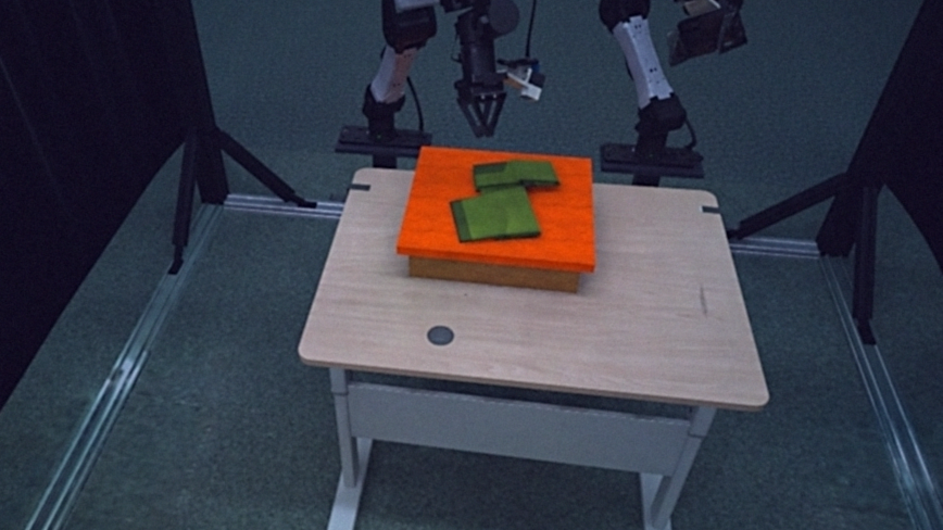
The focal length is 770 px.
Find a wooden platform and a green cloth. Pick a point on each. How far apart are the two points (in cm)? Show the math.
Wooden platform: pixel (419, 228), depth ≈ 145.7 cm
Green cloth: pixel (493, 214), depth ≈ 146.2 cm
Offset across the image ≈ 14.4 cm
Depth offset = 146.2 - 145.7 = 0.5 cm
Total distance = √(offset across the image² + depth offset²) = √(14.4² + 0.5²) = 14.4 cm
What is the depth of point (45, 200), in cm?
225.9
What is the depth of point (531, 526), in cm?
180.1
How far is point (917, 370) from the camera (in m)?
2.117
